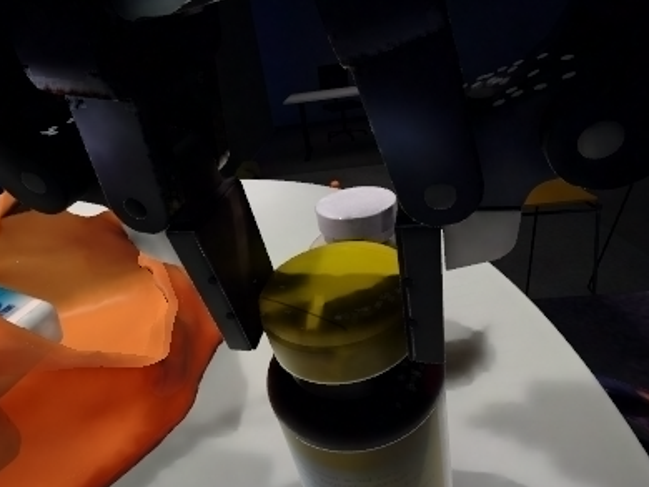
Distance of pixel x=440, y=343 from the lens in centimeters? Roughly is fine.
About 7 cm
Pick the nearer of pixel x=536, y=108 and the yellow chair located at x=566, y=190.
Pixel x=536, y=108
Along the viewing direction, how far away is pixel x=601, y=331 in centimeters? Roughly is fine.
About 37 cm
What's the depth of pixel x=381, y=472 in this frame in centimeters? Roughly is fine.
About 9 cm
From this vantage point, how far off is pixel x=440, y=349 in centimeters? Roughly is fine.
About 8 cm
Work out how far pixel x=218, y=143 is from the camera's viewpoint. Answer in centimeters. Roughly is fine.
About 8 cm
